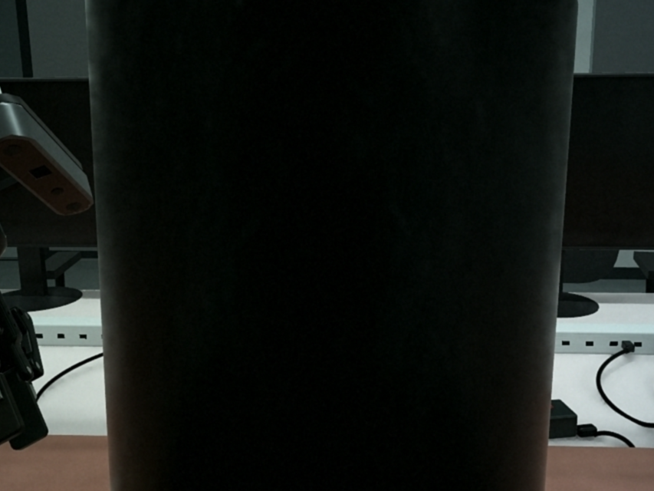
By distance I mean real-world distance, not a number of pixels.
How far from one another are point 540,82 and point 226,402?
0.060m

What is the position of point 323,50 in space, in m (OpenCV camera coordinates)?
(0.000, -0.023, 0.083)

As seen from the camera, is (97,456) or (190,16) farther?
(97,456)

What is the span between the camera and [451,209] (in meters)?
0.089

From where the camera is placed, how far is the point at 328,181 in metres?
0.085

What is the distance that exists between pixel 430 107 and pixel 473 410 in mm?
41

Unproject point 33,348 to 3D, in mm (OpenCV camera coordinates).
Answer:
(-198, 70, 484)

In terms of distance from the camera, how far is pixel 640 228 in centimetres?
140.1

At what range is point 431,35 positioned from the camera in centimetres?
8.4

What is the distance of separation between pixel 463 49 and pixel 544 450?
0.067 m

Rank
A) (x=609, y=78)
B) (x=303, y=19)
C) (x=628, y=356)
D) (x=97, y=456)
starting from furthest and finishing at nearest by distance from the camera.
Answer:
(x=609, y=78), (x=628, y=356), (x=97, y=456), (x=303, y=19)

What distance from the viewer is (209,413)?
0.095m

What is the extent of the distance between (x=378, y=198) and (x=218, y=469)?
43 mm

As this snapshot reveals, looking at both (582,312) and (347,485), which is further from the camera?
(582,312)

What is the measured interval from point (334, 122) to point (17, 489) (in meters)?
0.844

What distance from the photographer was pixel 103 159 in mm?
103

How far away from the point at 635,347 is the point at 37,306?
1.180 meters

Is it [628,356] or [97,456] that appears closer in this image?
[97,456]

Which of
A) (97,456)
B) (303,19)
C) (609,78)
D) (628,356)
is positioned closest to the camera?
(303,19)

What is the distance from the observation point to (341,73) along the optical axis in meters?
0.083

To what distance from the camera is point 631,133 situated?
1.365 m

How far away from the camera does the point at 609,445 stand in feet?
2.889

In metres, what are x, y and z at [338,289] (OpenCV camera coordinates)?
(0.001, 0.005, 0.088)
